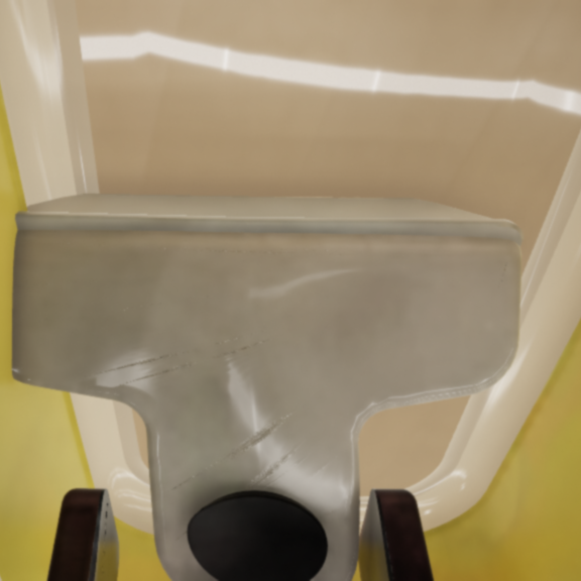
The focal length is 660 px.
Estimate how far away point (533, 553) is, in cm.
14.5
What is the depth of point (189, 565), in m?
0.11
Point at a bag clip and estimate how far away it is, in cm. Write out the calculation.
Pixel: (241, 463)
Endpoints: (33, 385), (480, 392)
Size in pixels = √((480 − 33)² + (392 − 385)²) = 447 px
Physical size ≈ 7.4 cm
Distance from the camera = focal length × physical size / size in pixels = 660 × 7.4 / 447 = 10.9 cm
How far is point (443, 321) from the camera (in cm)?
10.6
